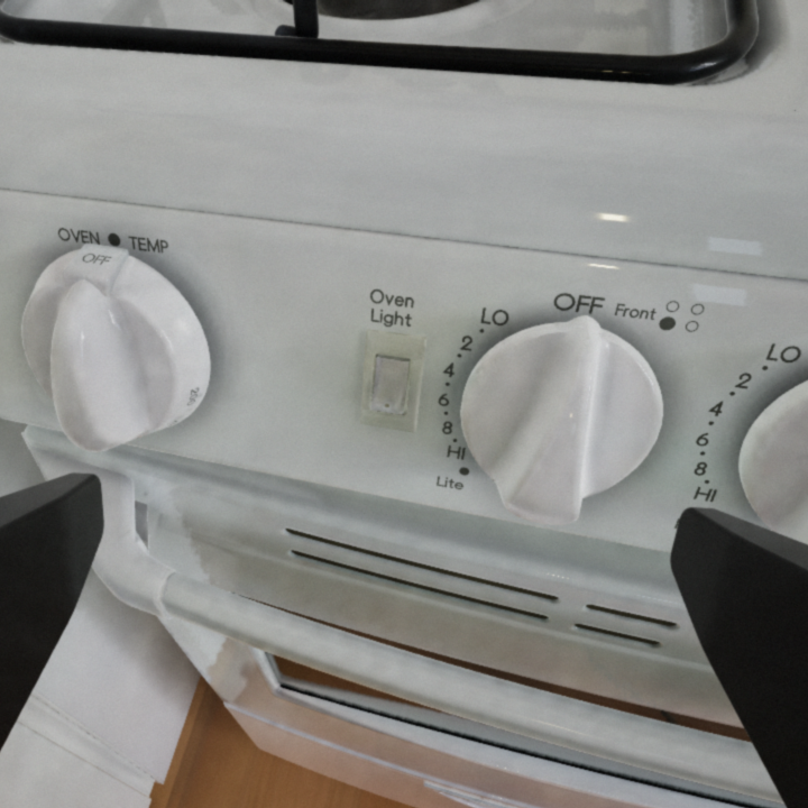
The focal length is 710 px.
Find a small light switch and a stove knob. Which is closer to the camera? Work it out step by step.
Small light switch: at (389, 378), depth ≈ 20.7 cm
Stove knob: at (575, 402), depth ≈ 16.6 cm
Depths: 16.6 < 20.7
Closer to the camera: stove knob
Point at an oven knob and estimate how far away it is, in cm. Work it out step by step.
Position in the image: (107, 314)
Opposite edges: (67, 253), (159, 430)
Span in pixels = sqrt((159 - 67)^2 + (430 - 253)^2) = 199 px
True span ≈ 5.7 cm
Distance from the camera = focal length * true span / span in pixels = 710 * 5.7 / 199 = 20.3 cm
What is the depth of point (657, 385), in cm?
17.6
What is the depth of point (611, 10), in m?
0.239
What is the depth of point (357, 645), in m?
0.257
